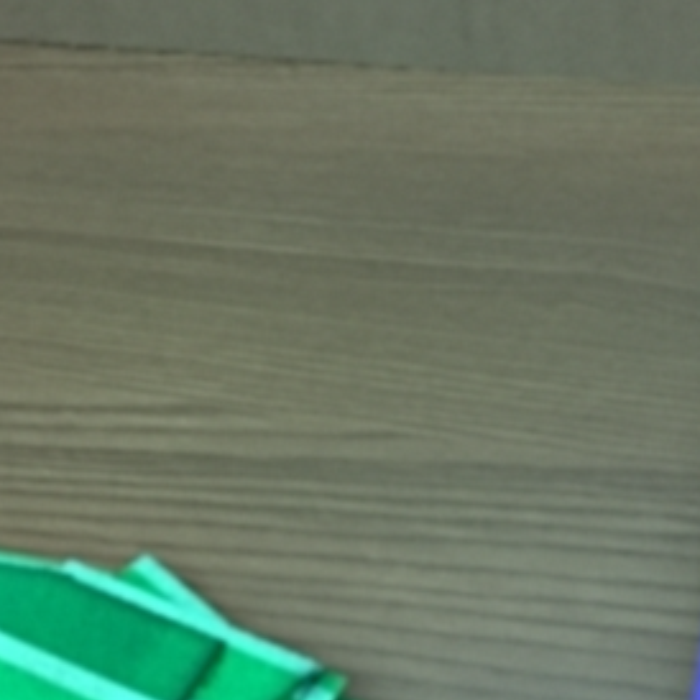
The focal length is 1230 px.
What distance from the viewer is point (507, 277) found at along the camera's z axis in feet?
1.549

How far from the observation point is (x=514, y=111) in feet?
1.880

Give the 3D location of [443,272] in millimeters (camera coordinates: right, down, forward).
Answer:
(36, -29, 479)

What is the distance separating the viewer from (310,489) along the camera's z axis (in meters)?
0.390

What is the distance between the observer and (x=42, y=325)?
1.555ft

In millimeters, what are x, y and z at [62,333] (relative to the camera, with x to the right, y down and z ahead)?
(-107, -5, 469)

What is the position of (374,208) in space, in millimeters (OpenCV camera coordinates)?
(10, -57, 519)

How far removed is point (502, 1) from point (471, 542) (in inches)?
11.99

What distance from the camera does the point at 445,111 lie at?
0.579 meters

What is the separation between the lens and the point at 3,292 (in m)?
0.494

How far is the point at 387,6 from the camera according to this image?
60.0 cm

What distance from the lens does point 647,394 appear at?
0.411m

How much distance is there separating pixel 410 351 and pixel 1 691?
19.9 centimetres

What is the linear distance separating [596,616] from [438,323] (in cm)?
14.7

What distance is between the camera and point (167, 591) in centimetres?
33.8
